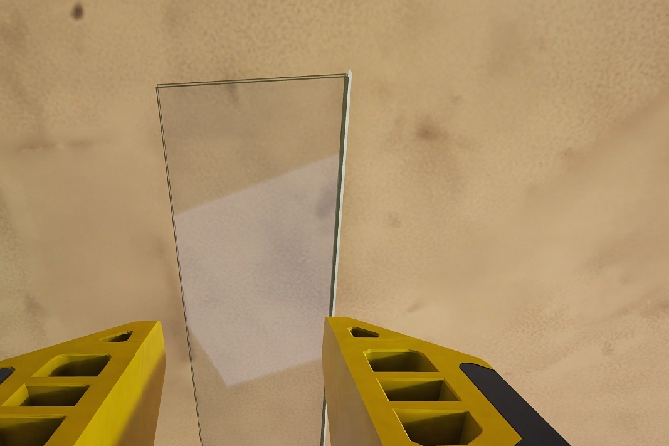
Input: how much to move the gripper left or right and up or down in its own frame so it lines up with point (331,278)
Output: It's 2.7 centimeters right and 3.0 centimeters down.
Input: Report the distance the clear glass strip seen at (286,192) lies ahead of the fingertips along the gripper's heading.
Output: Approximately 6.5 centimeters.
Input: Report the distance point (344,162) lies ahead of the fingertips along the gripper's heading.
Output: Approximately 6.5 centimeters.
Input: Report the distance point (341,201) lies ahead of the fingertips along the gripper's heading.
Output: Approximately 6.5 centimeters.
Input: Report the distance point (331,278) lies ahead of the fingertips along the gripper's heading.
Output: Approximately 6.5 centimeters.
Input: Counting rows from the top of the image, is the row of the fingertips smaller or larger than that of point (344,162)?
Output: The row number is larger for the fingertips.
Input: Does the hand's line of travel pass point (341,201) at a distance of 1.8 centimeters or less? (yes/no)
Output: No.
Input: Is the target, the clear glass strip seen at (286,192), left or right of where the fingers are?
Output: From what I can see, right.
